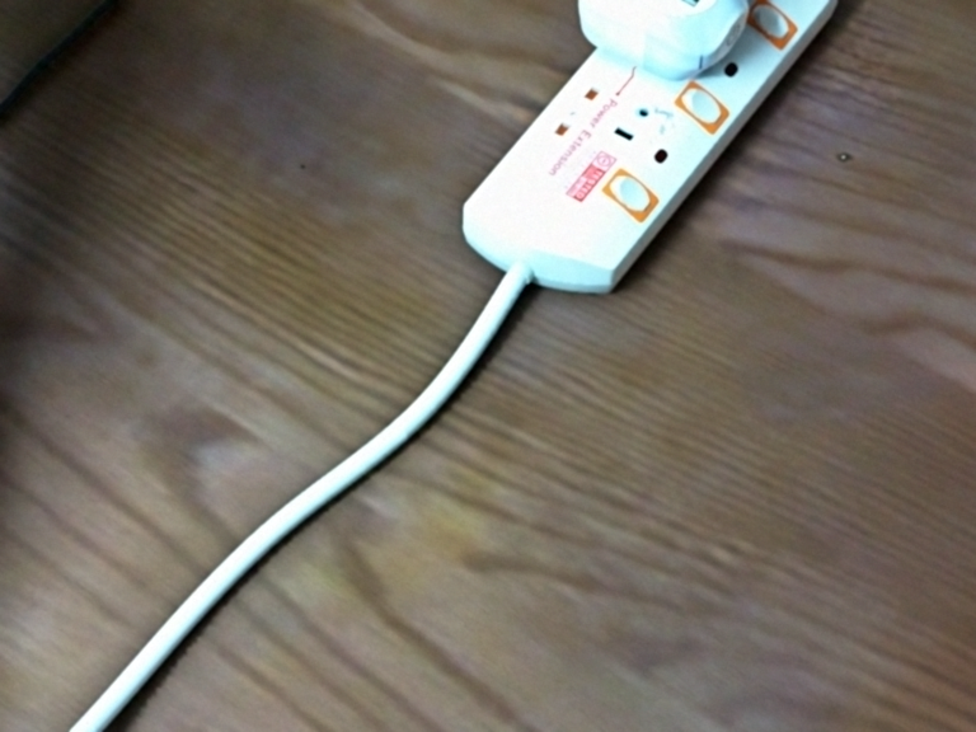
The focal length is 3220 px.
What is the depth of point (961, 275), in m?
1.286
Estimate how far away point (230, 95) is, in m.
1.329
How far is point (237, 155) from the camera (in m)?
1.311
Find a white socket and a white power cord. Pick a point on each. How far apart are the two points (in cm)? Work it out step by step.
White socket: pixel (603, 163), depth ~ 127.8 cm
White power cord: pixel (336, 478), depth ~ 121.5 cm
Offset across the image ~ 16.0 cm
Depth offset = 127.8 - 121.5 = 6.3 cm
Total distance = sqrt(offset across the image**2 + depth offset**2) = sqrt(16.0**2 + 6.3**2) = 17.2 cm
